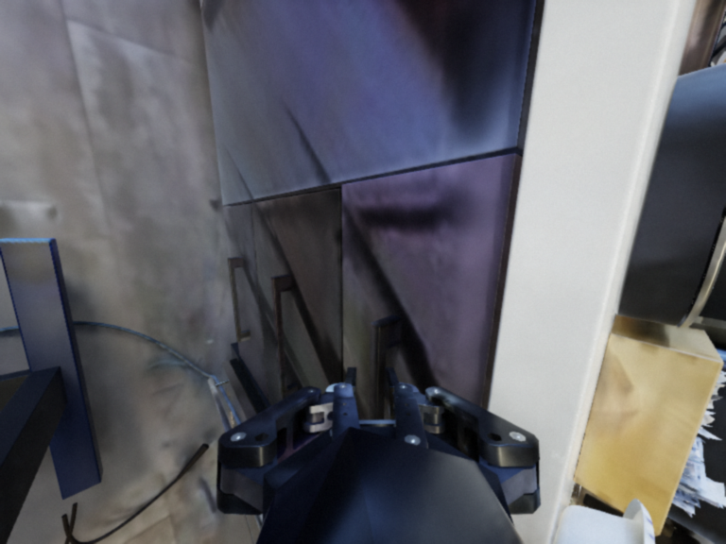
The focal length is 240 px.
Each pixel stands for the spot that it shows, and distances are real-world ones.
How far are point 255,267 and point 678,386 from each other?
22.94 inches

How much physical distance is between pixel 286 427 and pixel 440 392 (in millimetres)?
87

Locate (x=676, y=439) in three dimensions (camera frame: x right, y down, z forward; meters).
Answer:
(0.267, 0.143, 0.201)

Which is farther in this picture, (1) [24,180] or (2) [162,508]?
(2) [162,508]

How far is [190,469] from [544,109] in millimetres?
1228

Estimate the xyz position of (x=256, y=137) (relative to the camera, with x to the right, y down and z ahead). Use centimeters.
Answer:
(-17.8, -22.6, 39.6)

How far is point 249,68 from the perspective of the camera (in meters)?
0.382

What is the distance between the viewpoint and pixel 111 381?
640mm

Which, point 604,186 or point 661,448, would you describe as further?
point 661,448

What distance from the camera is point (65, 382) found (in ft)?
1.707

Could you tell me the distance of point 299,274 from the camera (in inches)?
13.39

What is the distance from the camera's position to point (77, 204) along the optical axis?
0.552 m

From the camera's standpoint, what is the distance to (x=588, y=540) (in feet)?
0.471

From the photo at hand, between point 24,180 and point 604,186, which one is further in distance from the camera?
point 24,180

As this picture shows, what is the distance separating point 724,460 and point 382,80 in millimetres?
507

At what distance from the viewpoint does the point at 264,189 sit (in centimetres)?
40.1

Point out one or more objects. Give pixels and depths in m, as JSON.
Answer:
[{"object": "cabinet drawer", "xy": [314, 313], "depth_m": 0.320}]

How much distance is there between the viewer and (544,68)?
4.12 inches
